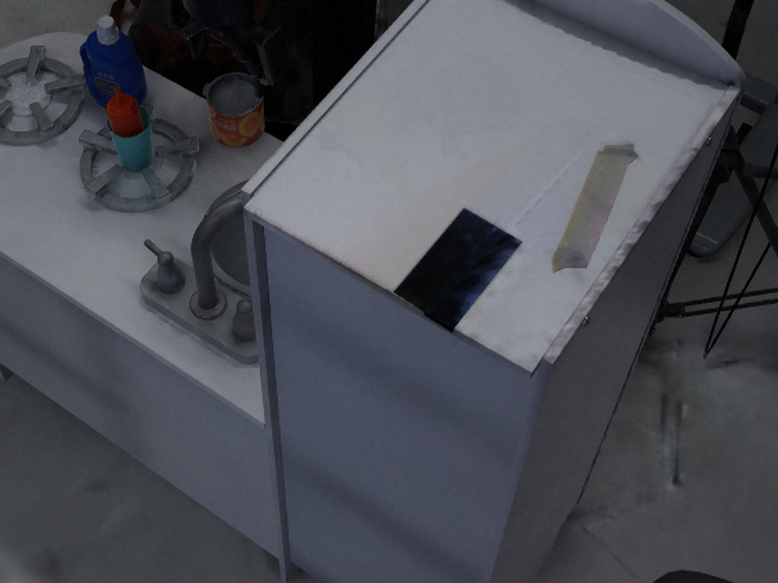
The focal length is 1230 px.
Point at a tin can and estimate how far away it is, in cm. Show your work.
Location: (238, 126)
Edge pixels: (210, 126), (263, 122)
Span in pixels = sqrt((263 - 210)^2 + (126 - 122)^2) = 53 px
Actual span: about 6.2 cm
Depth = focal length * actual span / span in pixels = 1230 * 6.2 / 53 = 143.9 cm
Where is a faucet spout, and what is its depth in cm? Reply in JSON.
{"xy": [205, 268], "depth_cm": 120.4}
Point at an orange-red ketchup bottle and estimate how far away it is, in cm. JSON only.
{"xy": [129, 113], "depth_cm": 131.8}
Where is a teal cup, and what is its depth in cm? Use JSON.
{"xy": [130, 159], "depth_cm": 136.4}
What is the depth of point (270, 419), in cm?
119.2
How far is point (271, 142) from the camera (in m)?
1.42
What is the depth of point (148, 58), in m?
1.80
